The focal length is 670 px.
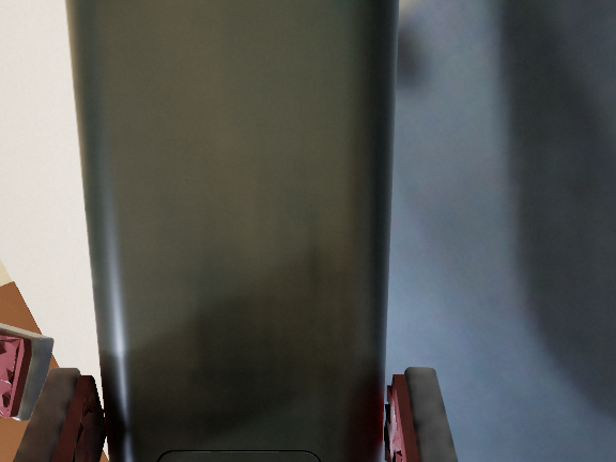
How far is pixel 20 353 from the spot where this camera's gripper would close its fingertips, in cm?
5.3

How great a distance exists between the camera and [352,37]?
0.322 ft

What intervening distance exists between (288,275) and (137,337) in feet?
0.09

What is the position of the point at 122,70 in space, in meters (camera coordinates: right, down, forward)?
(-0.027, -0.024, 0.099)

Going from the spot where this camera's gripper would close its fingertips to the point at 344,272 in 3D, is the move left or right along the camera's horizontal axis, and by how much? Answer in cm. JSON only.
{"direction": "right", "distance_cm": 1.7}

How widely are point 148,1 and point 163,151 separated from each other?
0.071ft

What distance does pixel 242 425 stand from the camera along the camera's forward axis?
11.3 centimetres

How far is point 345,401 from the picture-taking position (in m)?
0.11

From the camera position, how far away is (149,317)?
108mm

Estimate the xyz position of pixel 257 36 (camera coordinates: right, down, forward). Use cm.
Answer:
(-0.7, -2.8, 9.8)

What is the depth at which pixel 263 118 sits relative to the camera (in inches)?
3.96

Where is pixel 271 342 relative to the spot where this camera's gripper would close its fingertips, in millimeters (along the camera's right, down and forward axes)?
(6, -13, -14)

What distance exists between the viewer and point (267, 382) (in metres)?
0.11

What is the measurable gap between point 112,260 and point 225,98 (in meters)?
0.03

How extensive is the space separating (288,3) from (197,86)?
0.70 inches

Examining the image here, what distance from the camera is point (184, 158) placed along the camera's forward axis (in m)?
0.10

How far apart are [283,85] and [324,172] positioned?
14mm

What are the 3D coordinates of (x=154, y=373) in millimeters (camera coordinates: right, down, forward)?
(-25, 24, 111)

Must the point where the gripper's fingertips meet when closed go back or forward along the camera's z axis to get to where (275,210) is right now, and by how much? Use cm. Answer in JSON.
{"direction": "back", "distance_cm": 1.9}

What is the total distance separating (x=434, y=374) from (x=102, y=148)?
6.7 cm

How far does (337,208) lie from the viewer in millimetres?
104

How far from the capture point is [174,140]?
0.332ft
